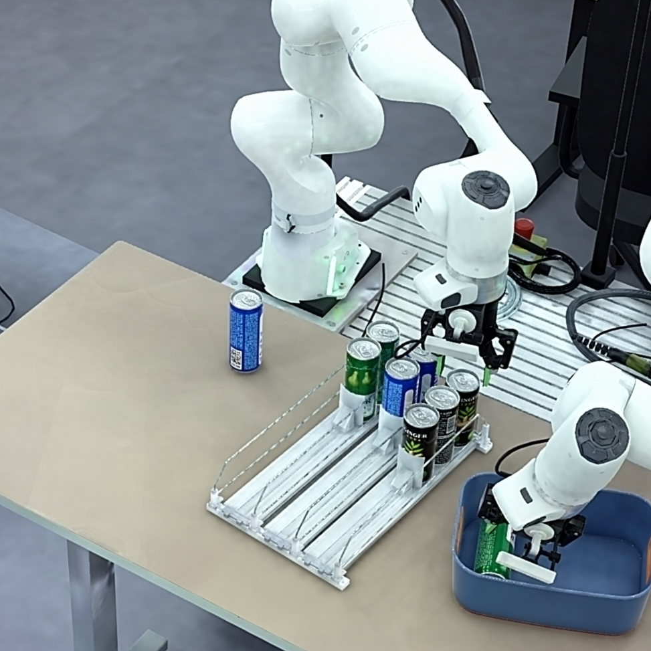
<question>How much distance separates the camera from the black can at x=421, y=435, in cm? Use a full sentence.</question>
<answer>The distance from the camera to the black can at x=421, y=435 is 263 centimeters.</answer>
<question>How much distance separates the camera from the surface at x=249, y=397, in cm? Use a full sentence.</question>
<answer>The distance from the camera to the surface at x=249, y=397 is 285 centimeters.</answer>
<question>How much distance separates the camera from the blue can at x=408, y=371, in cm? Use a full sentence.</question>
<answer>The distance from the camera to the blue can at x=408, y=371 is 270 centimeters.</answer>
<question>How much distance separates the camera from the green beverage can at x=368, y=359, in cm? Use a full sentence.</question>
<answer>The distance from the camera to the green beverage can at x=368, y=359 is 271 centimeters.</answer>
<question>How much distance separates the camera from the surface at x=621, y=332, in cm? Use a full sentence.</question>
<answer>The distance from the camera to the surface at x=621, y=332 is 323 centimeters.</answer>
